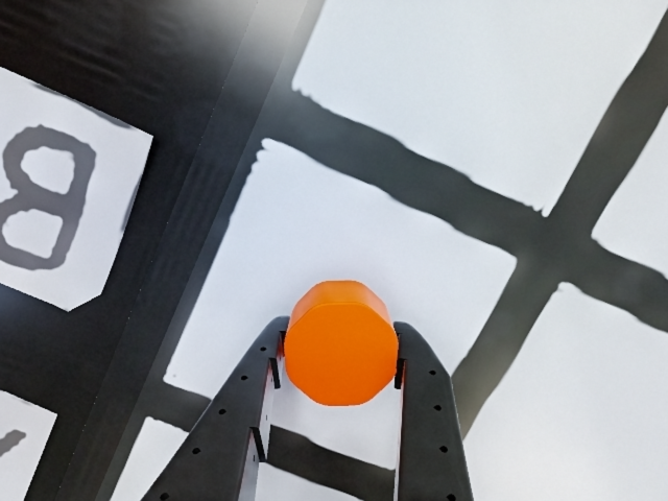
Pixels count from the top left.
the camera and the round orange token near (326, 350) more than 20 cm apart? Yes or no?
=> no
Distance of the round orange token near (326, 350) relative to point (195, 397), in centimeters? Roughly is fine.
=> about 6 cm
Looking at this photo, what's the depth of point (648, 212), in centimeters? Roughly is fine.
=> about 13 cm
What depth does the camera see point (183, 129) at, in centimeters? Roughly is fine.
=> about 12 cm
